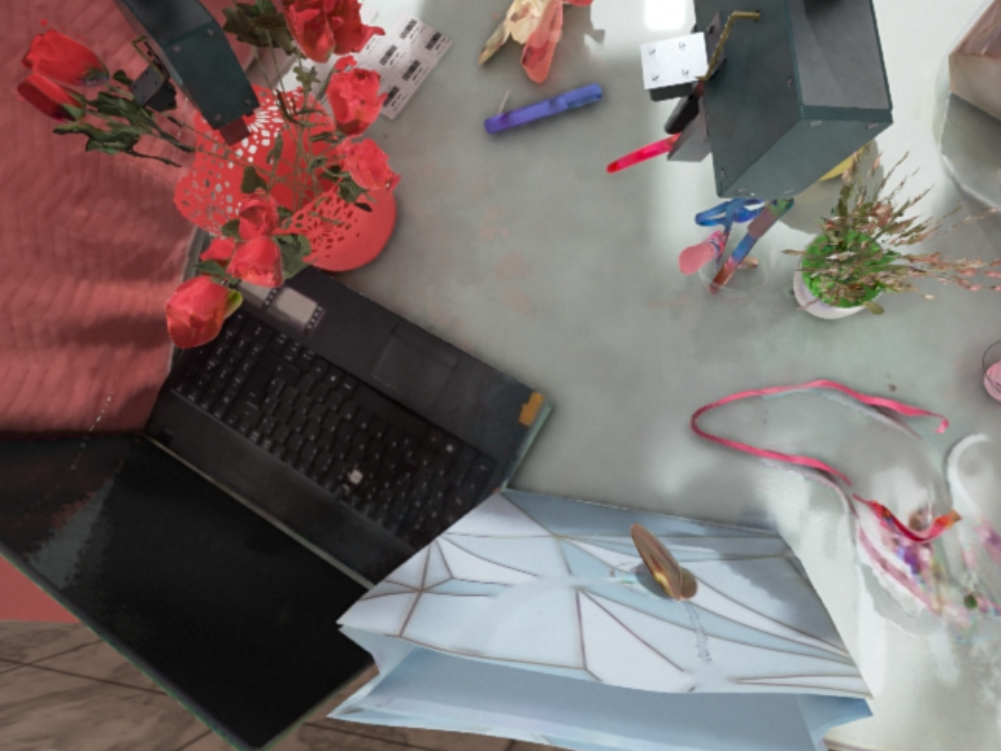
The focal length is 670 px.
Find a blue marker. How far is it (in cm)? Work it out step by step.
Location: (549, 106)
Endpoints: (485, 127), (565, 102)
Size in pixels = sqrt((565 - 485)**2 + (127 - 102)**2) = 84 px
Real size ~ 9.1 cm
Depth = focal length * real size / size in pixels = 670 * 9.1 / 84 = 72.6 cm
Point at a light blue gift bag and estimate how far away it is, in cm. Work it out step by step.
Location: (588, 623)
Endpoints: (364, 595), (856, 665)
Size in pixels = sqrt((856 - 364)**2 + (665 - 595)**2) = 497 px
Real size ~ 26.3 cm
Depth = focal length * real size / size in pixels = 670 * 26.3 / 497 = 35.5 cm
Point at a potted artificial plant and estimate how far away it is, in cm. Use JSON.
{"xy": [851, 284], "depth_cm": 54.7}
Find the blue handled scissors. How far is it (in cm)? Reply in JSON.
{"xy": [732, 206], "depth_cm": 55.5}
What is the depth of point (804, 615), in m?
0.392
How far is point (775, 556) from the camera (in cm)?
50.8
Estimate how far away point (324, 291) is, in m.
0.720
